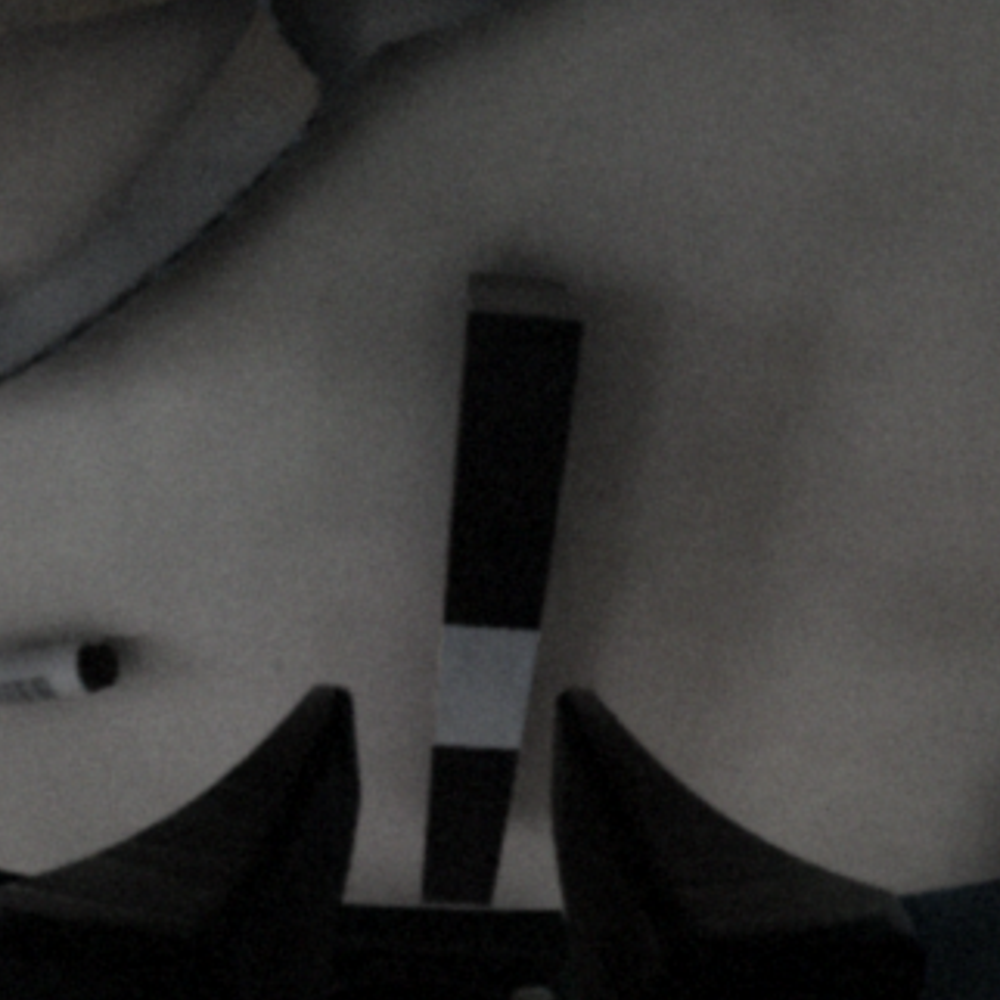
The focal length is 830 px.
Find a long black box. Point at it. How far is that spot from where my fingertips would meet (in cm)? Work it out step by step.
Where the fingertips would meet: at (455, 742), depth ≈ 12.3 cm
Long black box: at (520, 333), depth ≈ 12.0 cm
Forward = object depth - fingertip depth = 12.0 - 12.3 = -0.3 cm
Right of the fingertips ≈ 1.0 cm
Down from the fingertips ≈ -6.2 cm
Distance = √(forward² + right² + down²) = √((-0.3)² + 1.0² + (-6.2)²) = 6.3 cm
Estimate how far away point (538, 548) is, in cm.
13.8
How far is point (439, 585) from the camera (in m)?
0.177
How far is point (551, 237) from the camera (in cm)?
14.1
